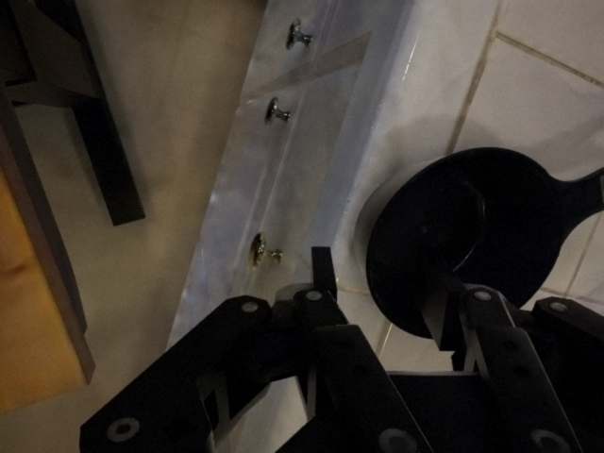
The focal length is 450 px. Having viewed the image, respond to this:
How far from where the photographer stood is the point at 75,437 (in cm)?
114.4

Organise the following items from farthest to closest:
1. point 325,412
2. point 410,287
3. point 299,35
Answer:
point 299,35 → point 410,287 → point 325,412

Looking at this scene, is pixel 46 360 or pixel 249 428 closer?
pixel 249 428

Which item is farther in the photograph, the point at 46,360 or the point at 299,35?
the point at 299,35

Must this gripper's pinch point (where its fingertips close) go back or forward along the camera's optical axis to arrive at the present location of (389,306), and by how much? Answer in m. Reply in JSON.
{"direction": "forward", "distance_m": 0.022}

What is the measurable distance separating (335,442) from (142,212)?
1.027m

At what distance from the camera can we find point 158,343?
1146mm

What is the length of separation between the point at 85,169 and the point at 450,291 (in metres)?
1.043

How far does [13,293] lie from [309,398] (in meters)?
0.269

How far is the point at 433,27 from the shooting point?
0.663ft

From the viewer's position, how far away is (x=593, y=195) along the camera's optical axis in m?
0.197

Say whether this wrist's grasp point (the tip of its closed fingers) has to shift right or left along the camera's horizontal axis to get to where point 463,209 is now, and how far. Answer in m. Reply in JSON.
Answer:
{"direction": "right", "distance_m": 0.054}

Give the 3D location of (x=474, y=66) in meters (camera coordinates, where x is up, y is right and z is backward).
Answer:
(0.076, 0.082, -0.212)

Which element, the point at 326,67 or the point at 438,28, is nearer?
the point at 438,28

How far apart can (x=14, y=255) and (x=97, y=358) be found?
3.071ft

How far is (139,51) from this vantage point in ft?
3.256

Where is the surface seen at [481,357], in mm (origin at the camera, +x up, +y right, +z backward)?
(-29, 39, -98)

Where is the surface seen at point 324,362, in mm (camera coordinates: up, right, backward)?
(-29, 5, -95)

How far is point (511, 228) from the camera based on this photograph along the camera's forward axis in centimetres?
21.6

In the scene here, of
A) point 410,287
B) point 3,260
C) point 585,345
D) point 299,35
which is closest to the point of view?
point 585,345

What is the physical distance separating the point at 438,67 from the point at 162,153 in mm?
935

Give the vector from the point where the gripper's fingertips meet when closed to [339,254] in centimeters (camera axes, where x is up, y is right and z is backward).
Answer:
(0.3, -0.9, -4.2)

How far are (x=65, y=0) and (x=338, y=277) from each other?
38.56 inches

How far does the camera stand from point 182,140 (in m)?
1.055

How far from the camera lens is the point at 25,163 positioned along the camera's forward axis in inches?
13.35

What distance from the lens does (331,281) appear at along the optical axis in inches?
5.52

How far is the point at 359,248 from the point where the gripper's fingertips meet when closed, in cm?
2.2
